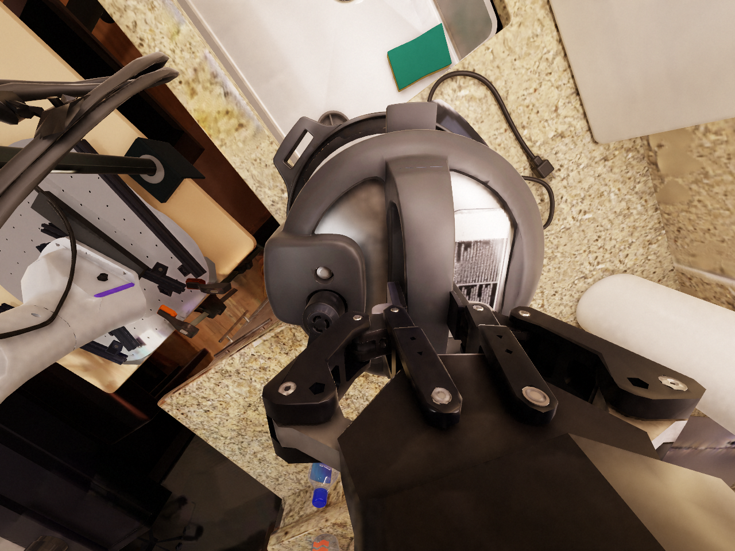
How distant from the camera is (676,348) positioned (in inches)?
14.49

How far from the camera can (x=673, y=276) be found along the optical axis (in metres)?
0.52

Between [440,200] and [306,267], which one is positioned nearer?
[440,200]

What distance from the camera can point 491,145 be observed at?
43.1 cm

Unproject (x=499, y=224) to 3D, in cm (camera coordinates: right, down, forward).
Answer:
(9.9, -3.8, 18.8)

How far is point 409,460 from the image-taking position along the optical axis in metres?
0.06

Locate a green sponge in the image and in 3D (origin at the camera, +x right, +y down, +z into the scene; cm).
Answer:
(422, 51), at (10.7, -43.6, 49.0)

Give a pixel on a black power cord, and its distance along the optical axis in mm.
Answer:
(540, 171), 427 mm

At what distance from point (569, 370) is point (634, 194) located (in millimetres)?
569

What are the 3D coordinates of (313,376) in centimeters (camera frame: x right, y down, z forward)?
(-1.8, 3.4, 8.5)

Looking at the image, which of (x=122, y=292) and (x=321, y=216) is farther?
(x=122, y=292)

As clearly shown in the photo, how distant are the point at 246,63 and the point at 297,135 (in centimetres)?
42.0

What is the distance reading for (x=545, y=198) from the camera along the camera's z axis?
463mm

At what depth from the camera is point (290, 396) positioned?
0.08 metres

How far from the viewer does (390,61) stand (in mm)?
497

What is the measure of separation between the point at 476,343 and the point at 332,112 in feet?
1.86

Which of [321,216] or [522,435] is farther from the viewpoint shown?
[321,216]

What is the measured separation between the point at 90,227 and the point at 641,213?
3.603 ft

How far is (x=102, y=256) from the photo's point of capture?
1.782 feet
